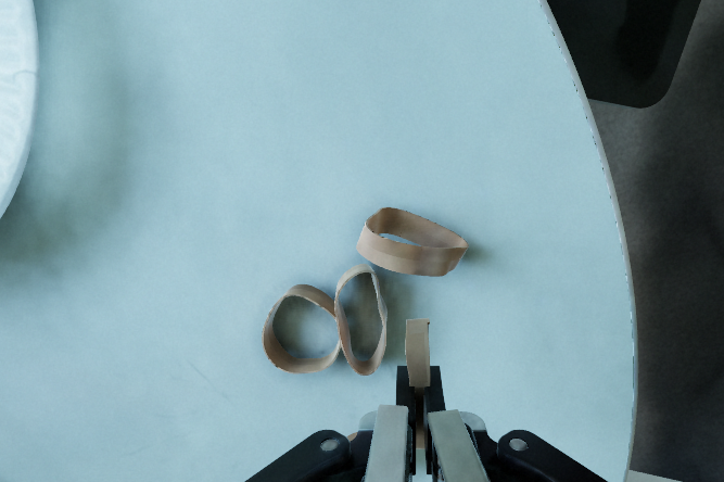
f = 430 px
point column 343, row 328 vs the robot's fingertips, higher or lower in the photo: Higher.
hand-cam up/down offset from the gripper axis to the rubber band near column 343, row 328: 0.3 inches up.
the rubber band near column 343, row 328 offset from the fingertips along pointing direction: 1.5 inches.
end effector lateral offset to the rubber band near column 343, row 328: 1.4 inches left.
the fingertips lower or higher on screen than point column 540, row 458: Higher.
